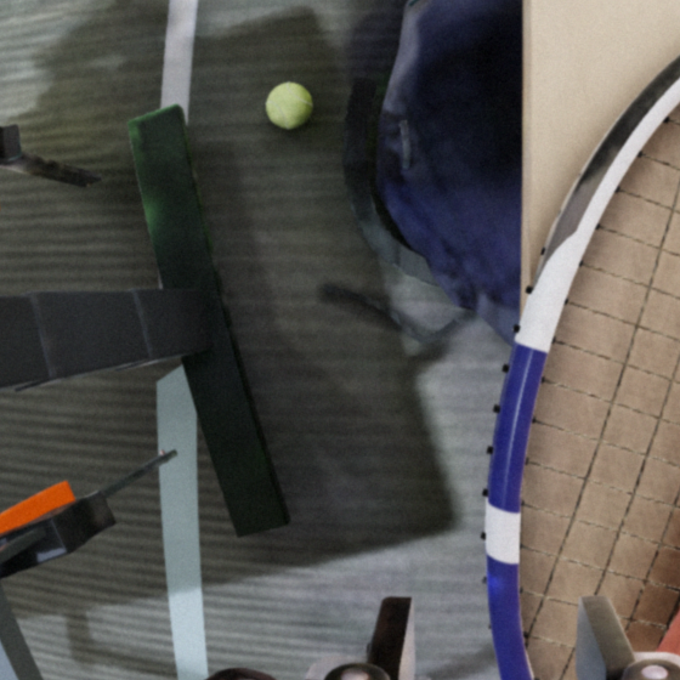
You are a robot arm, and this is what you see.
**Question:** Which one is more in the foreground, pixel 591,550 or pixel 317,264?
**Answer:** Pixel 591,550.

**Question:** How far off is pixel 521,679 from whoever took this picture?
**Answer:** About 21.3 cm.

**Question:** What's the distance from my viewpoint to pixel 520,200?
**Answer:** About 81.4 cm.

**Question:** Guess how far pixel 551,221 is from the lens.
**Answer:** About 22.7 cm.

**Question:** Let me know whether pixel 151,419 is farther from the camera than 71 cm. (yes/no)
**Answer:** Yes.

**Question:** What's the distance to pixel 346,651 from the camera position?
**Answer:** About 102.7 cm.

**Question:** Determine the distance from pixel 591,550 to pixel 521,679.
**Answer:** About 5.3 cm.

